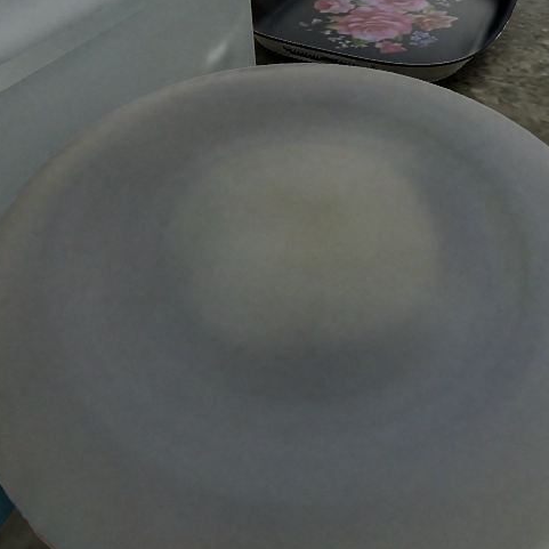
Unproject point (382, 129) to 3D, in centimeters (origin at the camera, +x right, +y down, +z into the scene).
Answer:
(1.5, -2.0, 5.3)

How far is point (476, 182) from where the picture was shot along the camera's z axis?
4.6 cm

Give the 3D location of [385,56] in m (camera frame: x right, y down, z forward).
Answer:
(0.086, -0.169, 0.295)

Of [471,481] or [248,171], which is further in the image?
[248,171]

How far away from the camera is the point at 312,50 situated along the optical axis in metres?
0.266

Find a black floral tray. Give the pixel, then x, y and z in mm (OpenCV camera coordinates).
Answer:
(465, 11), at (168, -232, 334)

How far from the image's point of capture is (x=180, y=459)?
0.095 feet

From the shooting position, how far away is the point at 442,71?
258 mm

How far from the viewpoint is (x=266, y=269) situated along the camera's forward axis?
3.9cm

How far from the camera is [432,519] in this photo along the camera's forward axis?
2.6 centimetres

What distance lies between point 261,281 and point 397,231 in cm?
1.6

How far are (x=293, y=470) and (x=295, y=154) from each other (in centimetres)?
3.7

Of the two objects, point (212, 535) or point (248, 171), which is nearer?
point (212, 535)

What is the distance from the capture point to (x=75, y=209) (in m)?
0.044

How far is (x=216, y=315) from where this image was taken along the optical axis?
37 mm

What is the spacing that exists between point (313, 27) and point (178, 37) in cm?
24.8
